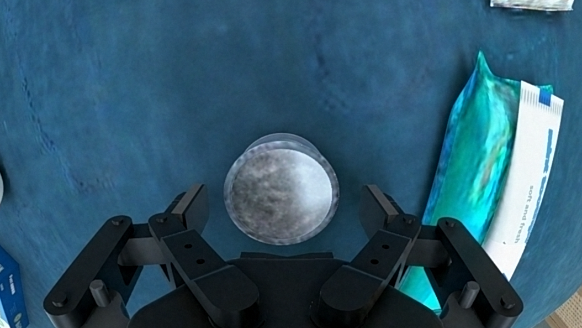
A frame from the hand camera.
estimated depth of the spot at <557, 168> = 15.3 cm
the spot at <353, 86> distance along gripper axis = 1.9 cm
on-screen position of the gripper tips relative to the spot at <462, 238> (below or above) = Above
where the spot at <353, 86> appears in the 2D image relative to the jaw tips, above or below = Above
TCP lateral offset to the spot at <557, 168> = Right: 27.2 cm
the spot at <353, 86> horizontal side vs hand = Right
